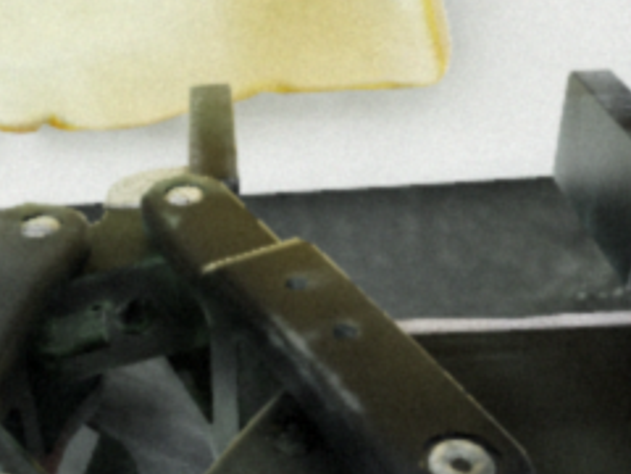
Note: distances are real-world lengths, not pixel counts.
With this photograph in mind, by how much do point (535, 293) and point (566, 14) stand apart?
0.093m

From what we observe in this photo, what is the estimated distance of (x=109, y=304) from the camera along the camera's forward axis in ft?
0.382

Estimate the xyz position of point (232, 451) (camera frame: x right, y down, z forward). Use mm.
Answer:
(-8, 20, 86)

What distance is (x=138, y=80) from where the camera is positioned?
0.217 m

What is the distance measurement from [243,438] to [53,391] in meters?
0.043

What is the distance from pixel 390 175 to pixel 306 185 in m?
0.022

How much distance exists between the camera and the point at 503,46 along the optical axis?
0.769 ft

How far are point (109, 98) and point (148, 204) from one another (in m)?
0.111

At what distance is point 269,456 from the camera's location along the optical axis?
0.085m

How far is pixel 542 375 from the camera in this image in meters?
0.095

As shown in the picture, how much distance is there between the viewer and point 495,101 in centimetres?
23.9

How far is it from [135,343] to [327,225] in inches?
6.31

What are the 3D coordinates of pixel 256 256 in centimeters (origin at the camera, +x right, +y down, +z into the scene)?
(-0.6, 0.2, 10.0)

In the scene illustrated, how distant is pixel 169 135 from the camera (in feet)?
0.817

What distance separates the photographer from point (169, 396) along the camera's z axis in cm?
32.2

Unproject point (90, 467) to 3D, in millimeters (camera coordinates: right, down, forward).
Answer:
(-74, 76, 302)

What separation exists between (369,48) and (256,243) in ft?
0.349

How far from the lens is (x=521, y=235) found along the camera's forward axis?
0.903 feet
